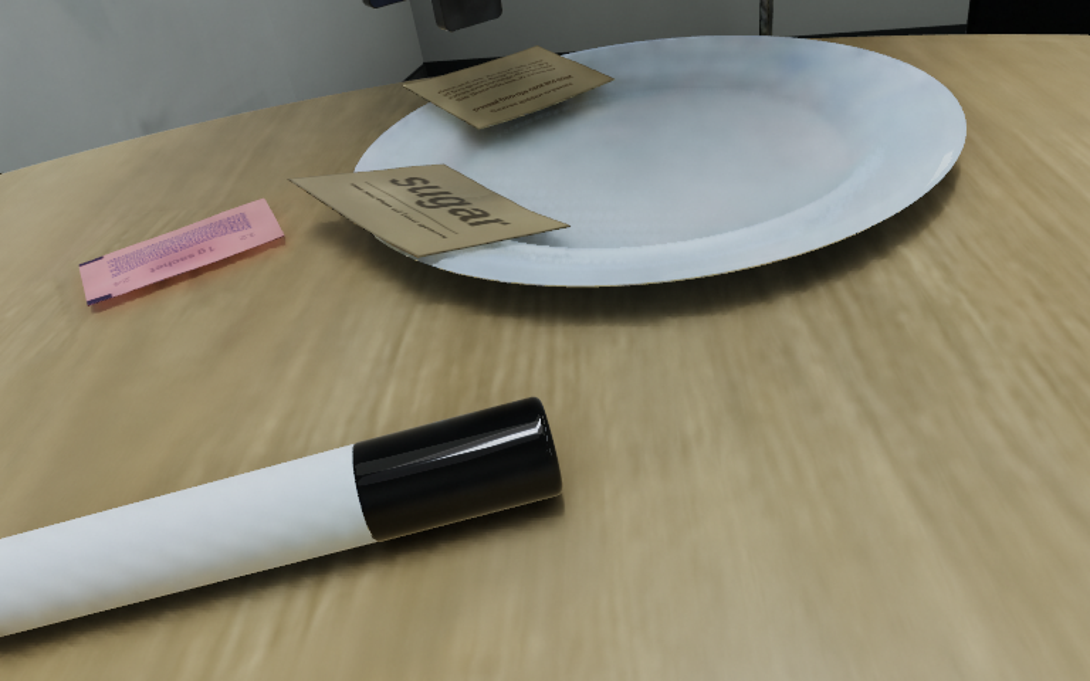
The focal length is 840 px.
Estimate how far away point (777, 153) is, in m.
0.264
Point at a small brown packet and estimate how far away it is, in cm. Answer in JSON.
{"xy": [549, 81], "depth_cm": 32.1}
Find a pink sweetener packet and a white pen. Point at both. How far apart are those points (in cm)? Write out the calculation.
Pink sweetener packet: at (217, 243), depth ≈ 26.7 cm
White pen: at (303, 527), depth ≈ 14.4 cm
Offset across the image ≈ 8.8 cm
Depth offset = 26.7 - 14.4 = 12.3 cm
Distance = √(offset across the image² + depth offset²) = √(8.8² + 12.3²) = 15.1 cm
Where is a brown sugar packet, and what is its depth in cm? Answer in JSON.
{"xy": [403, 210], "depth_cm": 24.1}
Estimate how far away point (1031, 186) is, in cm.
22.7
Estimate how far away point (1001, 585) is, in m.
0.130
